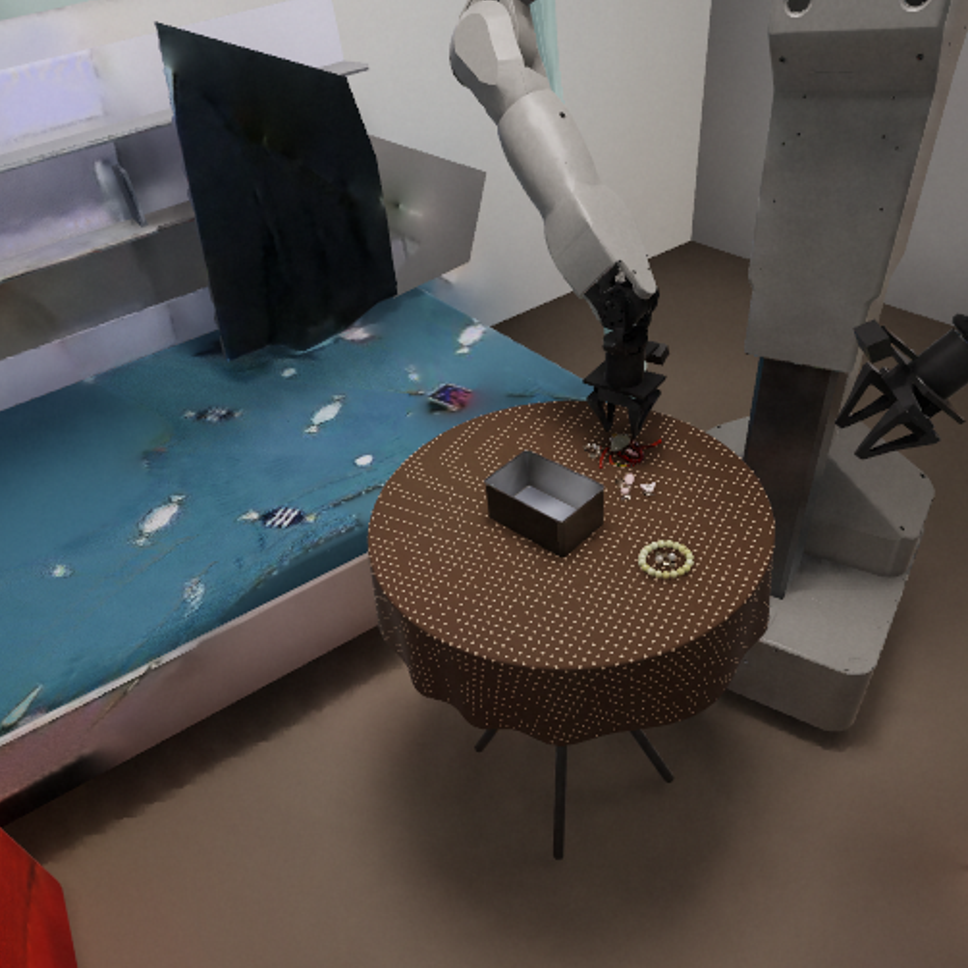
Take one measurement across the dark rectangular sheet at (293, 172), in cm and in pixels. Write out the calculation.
Physical size: about 51.1 cm
Endpoints: (187, 195), (375, 155)
Size in pixels = sqrt((375 - 187)^2 + (195 - 155)^2) = 192 px
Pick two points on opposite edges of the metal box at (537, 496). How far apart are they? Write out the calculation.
Physical size: about 16.9 cm
Endpoints: (495, 472), (596, 530)
Size in pixels = sqrt((596 - 495)^2 + (530 - 472)^2) = 116 px
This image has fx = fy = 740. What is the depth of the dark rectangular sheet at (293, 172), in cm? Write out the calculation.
Depth = focal length * physical size / size in pixels = 740 * 51.1 / 192 = 196.9 cm
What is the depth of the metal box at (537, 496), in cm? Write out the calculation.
Depth = focal length * physical size / size in pixels = 740 * 16.9 / 116 = 107.8 cm
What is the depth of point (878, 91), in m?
0.908
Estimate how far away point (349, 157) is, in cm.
194.5
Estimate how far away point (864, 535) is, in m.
1.473
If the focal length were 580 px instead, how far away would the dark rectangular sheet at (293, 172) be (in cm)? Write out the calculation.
Depth = focal length * physical size / size in pixels = 580 * 51.1 / 192 = 154.4 cm
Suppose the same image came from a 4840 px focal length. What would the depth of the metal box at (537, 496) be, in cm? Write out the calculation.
Depth = focal length * physical size / size in pixels = 4840 * 16.9 / 116 = 705.1 cm
